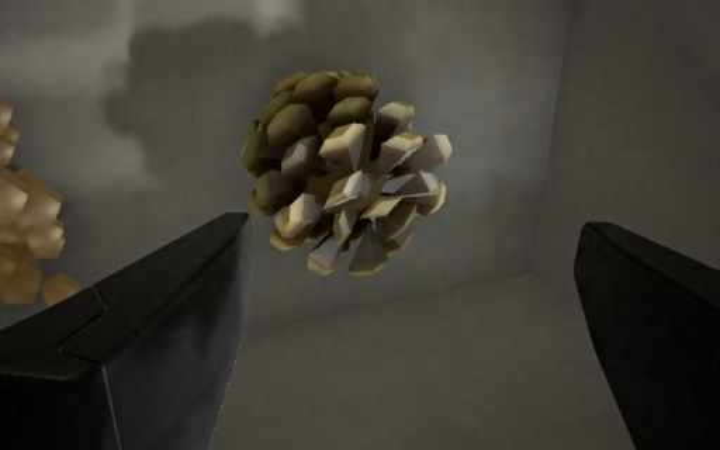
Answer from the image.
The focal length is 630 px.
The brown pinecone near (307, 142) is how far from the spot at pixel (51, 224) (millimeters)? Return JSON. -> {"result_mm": 55}
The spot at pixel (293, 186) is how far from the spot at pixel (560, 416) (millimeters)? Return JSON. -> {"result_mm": 89}
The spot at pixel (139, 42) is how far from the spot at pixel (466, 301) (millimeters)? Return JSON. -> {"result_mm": 127}
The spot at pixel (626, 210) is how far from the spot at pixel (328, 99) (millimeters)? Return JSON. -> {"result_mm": 96}
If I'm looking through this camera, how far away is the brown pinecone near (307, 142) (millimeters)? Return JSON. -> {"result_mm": 134}
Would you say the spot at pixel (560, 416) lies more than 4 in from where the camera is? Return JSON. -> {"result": true}
